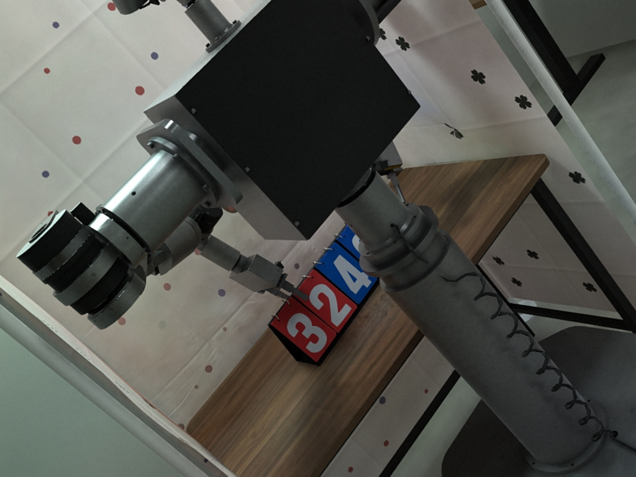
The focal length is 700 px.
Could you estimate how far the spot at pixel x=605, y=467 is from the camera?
1.37 meters
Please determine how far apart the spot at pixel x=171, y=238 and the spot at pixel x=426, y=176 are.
0.86 meters
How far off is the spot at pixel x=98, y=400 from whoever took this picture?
1.07 meters
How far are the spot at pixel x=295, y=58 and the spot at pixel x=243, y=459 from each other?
0.90 meters
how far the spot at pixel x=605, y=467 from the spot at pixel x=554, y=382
0.20 meters
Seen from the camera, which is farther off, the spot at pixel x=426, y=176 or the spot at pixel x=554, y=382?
the spot at pixel x=426, y=176
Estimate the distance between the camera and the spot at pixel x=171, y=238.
1.39 meters
